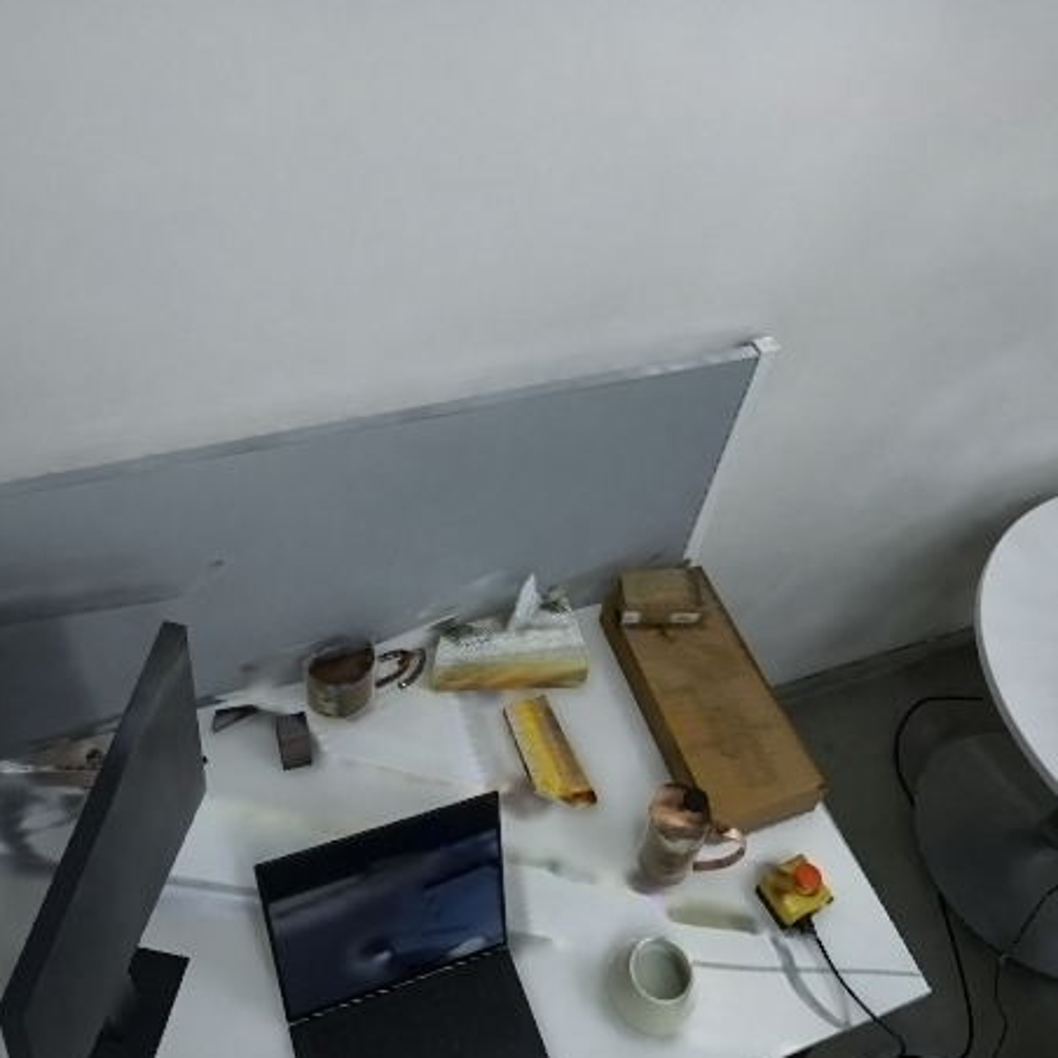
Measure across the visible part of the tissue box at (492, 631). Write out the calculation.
Physical size ~ 22.3 cm
Edges: (442, 631), (579, 631)
Apparent size = 579 - 442 = 137 px
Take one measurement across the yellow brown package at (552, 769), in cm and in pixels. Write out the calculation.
Physical size ~ 19.1 cm
Edges: (519, 702), (572, 809)
Apparent size = sqrt((572 - 519)**2 + (809 - 702)**2) = 119 px
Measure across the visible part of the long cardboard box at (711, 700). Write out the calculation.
Physical size ~ 20.3 cm
Edges: (650, 730), (763, 676)
Apparent size = sqrt((763 - 650)**2 + (730 - 676)**2) = 125 px
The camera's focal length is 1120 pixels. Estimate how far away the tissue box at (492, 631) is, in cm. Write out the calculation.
Depth = focal length * physical size / apparent size = 1120 * 22.3 / 137 = 182.3 cm
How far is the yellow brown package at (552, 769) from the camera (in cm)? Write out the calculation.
Depth = focal length * physical size / apparent size = 1120 * 19.1 / 119 = 179.8 cm
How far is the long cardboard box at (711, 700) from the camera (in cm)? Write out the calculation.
Depth = focal length * physical size / apparent size = 1120 * 20.3 / 125 = 181.9 cm
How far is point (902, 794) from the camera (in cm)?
263.8
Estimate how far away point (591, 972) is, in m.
1.57
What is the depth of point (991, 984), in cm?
237.3
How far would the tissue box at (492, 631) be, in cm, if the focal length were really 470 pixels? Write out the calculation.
Depth = focal length * physical size / apparent size = 470 * 22.3 / 137 = 76.5 cm
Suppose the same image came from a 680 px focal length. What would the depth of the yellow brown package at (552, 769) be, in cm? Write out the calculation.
Depth = focal length * physical size / apparent size = 680 * 19.1 / 119 = 109.1 cm
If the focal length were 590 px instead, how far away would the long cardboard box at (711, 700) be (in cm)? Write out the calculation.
Depth = focal length * physical size / apparent size = 590 * 20.3 / 125 = 95.8 cm
